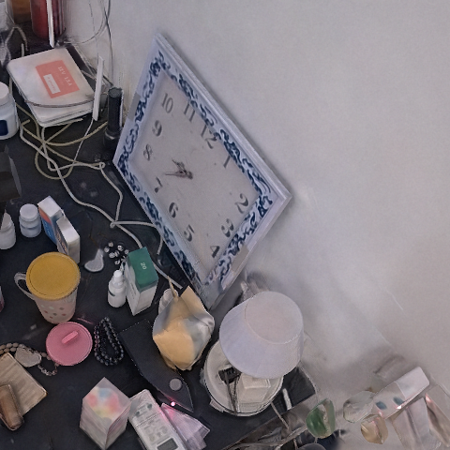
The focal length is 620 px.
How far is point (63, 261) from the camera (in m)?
0.986
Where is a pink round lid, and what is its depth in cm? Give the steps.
Pixel: (66, 346)
Edges: (47, 354), (89, 333)
Apparent size = sqrt((89 - 47)^2 + (354 - 333)^2) = 47 px
Actual size: about 7.5 cm
Distance = focal length * actual size / apparent size = 620 * 7.5 / 47 = 98.9 cm
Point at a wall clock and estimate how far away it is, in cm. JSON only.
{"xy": [187, 202], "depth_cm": 110.2}
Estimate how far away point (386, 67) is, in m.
0.641
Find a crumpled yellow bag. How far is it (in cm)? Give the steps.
Pixel: (190, 336)
Edges: (156, 317), (211, 334)
Apparent size = sqrt((211 - 156)^2 + (334 - 317)^2) = 58 px
Actual size: about 9.6 cm
Distance = focal length * actual size / apparent size = 620 * 9.6 / 58 = 102.6 cm
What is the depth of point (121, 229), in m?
1.176
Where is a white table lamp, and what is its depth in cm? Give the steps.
Pixel: (247, 347)
Edges: (219, 337), (288, 372)
Apparent size = sqrt((288 - 219)^2 + (372 - 337)^2) = 77 px
Actual size: about 11.0 cm
Distance = focal length * actual size / apparent size = 620 * 11.0 / 77 = 88.6 cm
